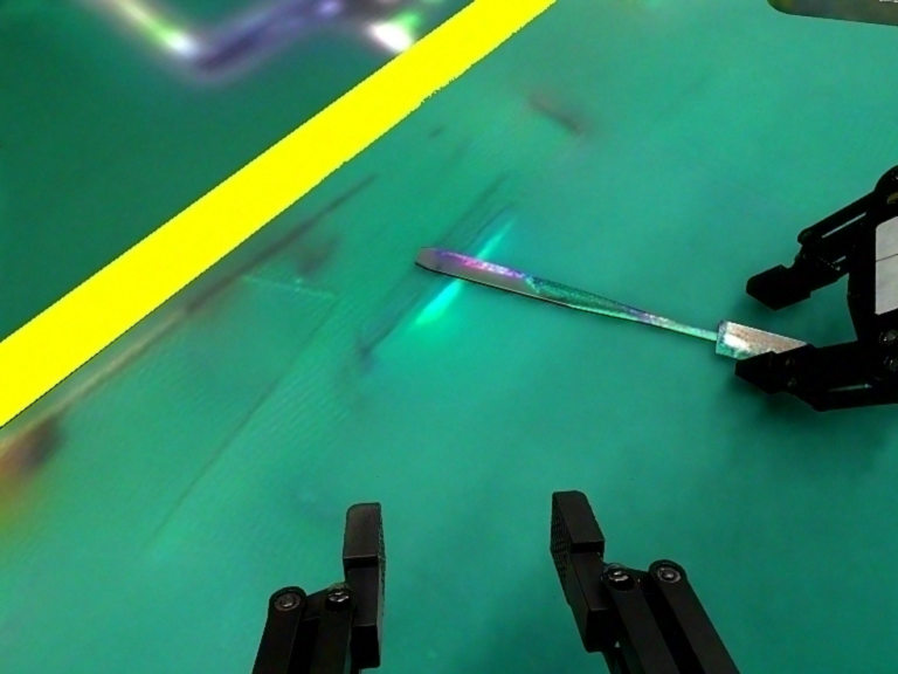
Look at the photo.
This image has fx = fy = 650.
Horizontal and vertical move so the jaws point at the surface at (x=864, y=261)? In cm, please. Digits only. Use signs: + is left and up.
(-15.1, 3.7)
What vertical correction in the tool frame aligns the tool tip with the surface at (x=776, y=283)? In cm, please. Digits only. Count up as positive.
1.5
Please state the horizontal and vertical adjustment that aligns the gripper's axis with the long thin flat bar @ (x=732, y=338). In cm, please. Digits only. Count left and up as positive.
(-13.1, -1.1)
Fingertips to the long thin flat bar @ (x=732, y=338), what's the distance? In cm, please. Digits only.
18.7
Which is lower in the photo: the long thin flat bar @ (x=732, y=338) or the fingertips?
the fingertips
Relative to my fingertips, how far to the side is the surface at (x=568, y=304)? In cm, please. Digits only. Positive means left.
-6.1
